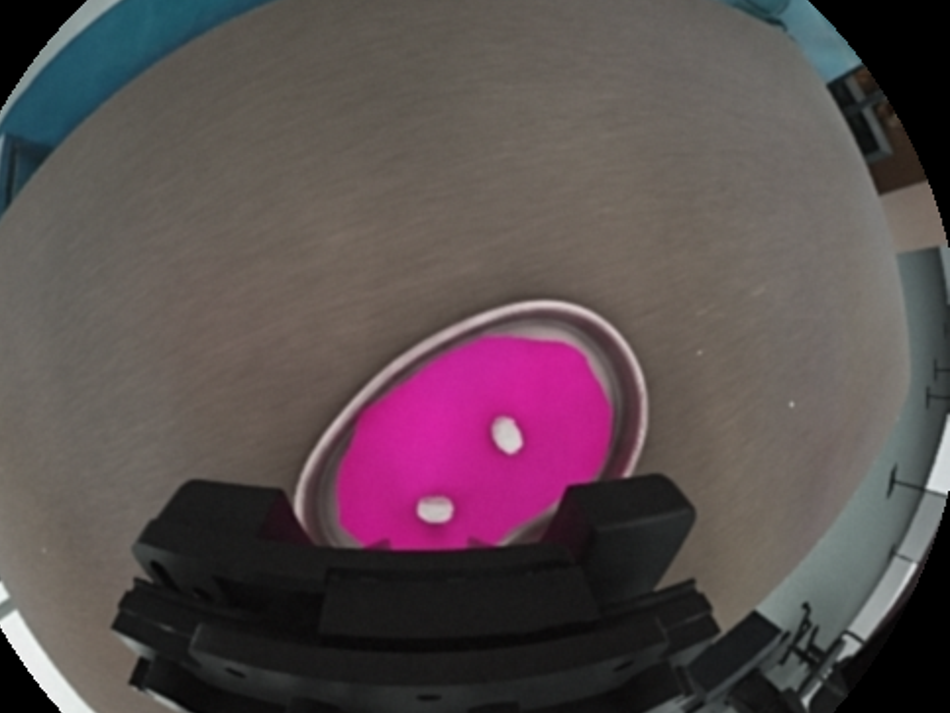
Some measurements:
Looking at the image, is the kidney shaped tray seen at 611,370 situated on the gripper's left or right? Answer: Right.
Is the point at 101,327 on the left or right of the gripper as seen in the photo? Answer: Left.
Give me the side offset to the point at 458,144, measured from the fingertips. In cm, please. Answer: Right by 2.0 centimetres.
What three-part shift, in the hand's frame, reaches the point at 413,73? In cm, please. Answer: Left by 0.7 centimetres, up by 23.9 centimetres, forward by 12.5 centimetres.
What is the projected distance from the fingertips to the kidney shaped tray seen at 611,370 along the approach direction? In cm, please. Answer: Around 5.8 centimetres.
Find how much the point at 101,327 is above or below the end effector axis, per the wrist camera. In cm, please. Answer: Up by 9.4 centimetres.
